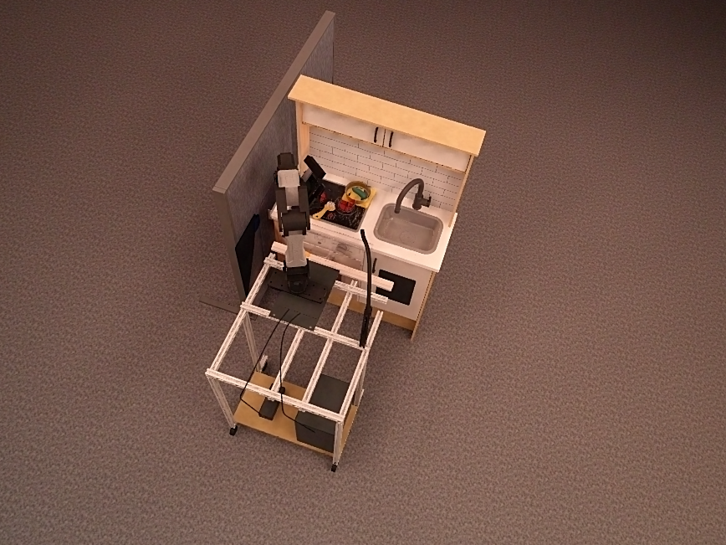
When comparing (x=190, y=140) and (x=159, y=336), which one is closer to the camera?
(x=159, y=336)

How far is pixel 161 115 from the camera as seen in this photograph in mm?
3234

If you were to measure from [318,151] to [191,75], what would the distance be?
1.653 meters

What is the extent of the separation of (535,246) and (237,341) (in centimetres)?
158.0

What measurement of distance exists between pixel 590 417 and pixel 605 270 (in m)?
0.815

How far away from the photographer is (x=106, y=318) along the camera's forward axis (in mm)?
2563

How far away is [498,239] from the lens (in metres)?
2.940

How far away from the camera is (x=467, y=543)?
216.1 cm

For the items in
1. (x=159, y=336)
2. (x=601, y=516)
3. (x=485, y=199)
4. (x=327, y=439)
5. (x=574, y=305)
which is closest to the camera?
(x=327, y=439)

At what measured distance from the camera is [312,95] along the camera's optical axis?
1.858 m

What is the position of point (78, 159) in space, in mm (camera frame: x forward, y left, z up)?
(3027, 1487, 589)

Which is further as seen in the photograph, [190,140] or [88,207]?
[190,140]

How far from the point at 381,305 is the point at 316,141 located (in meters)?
0.744

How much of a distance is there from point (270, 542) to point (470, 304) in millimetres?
1371

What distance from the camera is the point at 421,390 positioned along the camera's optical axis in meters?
2.479

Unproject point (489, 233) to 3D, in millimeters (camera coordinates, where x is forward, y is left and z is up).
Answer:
(2957, -667, 202)

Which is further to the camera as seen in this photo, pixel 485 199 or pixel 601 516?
pixel 485 199

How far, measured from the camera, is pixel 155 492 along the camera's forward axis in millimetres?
2192

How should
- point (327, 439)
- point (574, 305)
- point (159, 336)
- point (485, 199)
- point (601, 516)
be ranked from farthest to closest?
point (485, 199)
point (574, 305)
point (159, 336)
point (601, 516)
point (327, 439)

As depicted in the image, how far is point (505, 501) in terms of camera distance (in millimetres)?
2251

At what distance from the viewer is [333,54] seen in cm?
253.9

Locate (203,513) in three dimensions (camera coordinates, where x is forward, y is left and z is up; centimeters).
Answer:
(216.3, 61.1, -92.4)

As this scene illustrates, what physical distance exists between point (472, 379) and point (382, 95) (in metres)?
1.849
